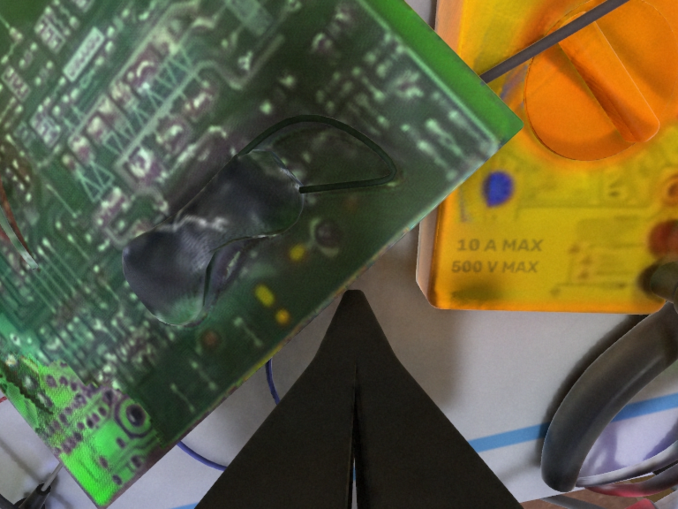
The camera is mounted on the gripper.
1. What's the range from the camera to the surface at [309, 303] (inches)?
3.4in
2. Please tell me the depth of the surface at [626, 25] as seen from the camera. Report lengths in inches.
3.3in
3. Guess how far the surface at [276, 345] is from the lens. Report lengths in inches.
3.6in
4. Is it more than 1in from the camera to the surface at [338, 49]?
Yes
5. Depth of the surface at [656, 193] from the viewer (inches)?
3.8in
6. What is the distance between the camera and the surface at [663, 115] (inches)?
3.6in
7. Tell me the distance from the viewpoint to the surface at [455, 206]. Report lengths in inches.
3.9in
